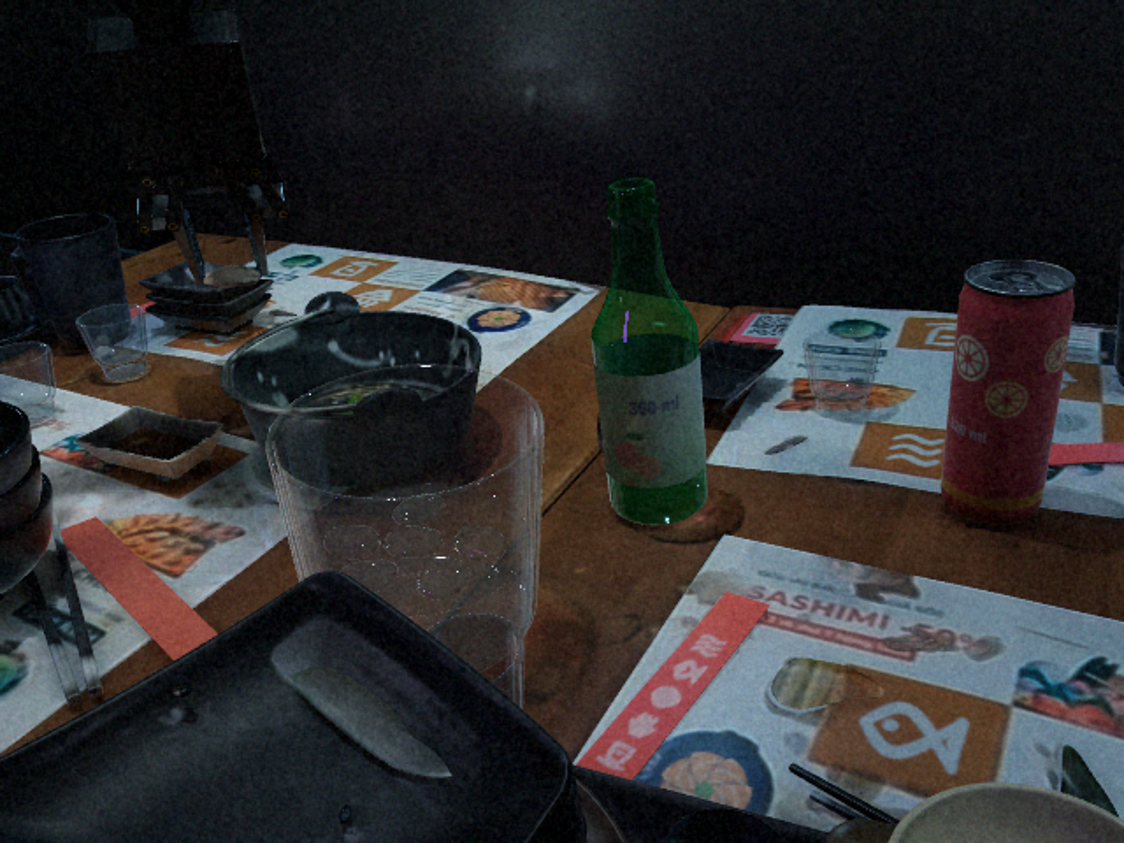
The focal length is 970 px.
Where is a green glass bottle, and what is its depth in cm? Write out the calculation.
Position in the image: (633, 343)
Endpoints: (629, 179), (662, 524)
Size in pixels = √((662 − 629)² + (524 − 179)²) = 347 px
Real size ≈ 20.9 cm
Distance = focal length × real size / size in pixels = 970 × 20.9 / 347 = 58.4 cm
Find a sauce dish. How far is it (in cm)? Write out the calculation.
Position in the image: (181, 445)
Endpoints: (96, 429), (210, 453)
Size in pixels = √((210 − 96)² + (453 − 429)²) = 116 px
Real size ≈ 8.7 cm
Distance = focal length × real size / size in pixels = 970 × 8.7 / 116 = 72.8 cm
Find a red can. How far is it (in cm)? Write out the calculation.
Position in the image: (1015, 357)
Endpoints: (982, 523), (1023, 260)
Size in pixels = √((1023 − 982)² + (523 − 260)²) = 266 px
Real size ≈ 15.1 cm
Distance = focal length × real size / size in pixels = 970 × 15.1 / 266 = 55.1 cm
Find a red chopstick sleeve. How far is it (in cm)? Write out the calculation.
Position in the image: (102, 554)
Endpoints: (119, 602), (150, 570)
Size in pixels = √((150 − 119)² + (602 − 570)²) = 45 px
Real size ≈ 2.7 cm
Distance = focal length × real size / size in pixels = 970 × 2.7 / 45 = 58.2 cm
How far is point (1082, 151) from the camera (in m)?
1.285
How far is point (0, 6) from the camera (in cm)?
216.9
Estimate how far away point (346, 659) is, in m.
0.350
